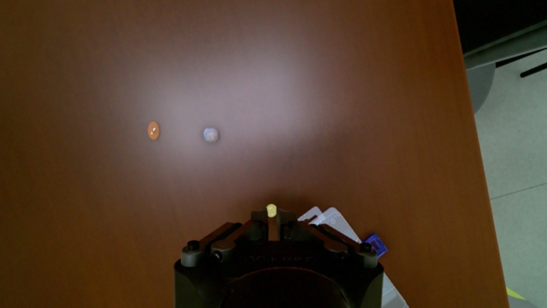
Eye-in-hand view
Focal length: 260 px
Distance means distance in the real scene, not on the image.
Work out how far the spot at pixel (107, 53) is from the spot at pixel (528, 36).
Roughly 484mm in a straight line.
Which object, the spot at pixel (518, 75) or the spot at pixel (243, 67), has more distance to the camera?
the spot at pixel (518, 75)
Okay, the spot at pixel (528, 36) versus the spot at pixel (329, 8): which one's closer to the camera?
The spot at pixel (329, 8) is nearer.
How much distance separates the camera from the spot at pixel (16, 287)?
The depth is 280mm.
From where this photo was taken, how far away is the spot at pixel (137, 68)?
About 264mm from the camera.
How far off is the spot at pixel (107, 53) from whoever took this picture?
The camera is 261mm from the spot at pixel (107, 53).
